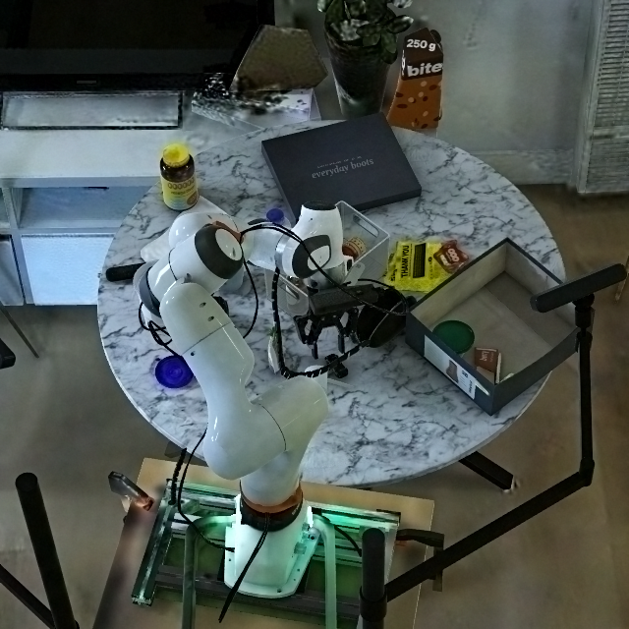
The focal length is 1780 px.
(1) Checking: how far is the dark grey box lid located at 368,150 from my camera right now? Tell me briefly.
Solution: 13.8 feet.
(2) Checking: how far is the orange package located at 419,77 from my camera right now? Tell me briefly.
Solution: 14.1 feet.
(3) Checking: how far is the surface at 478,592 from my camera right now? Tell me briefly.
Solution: 14.2 feet.
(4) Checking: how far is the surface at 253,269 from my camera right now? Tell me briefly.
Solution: 13.2 feet.
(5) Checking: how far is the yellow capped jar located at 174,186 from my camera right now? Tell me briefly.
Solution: 13.3 feet.
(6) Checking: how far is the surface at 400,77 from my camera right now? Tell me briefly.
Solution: 14.1 feet.
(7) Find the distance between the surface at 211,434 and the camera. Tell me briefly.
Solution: Roughly 10.4 feet from the viewpoint.
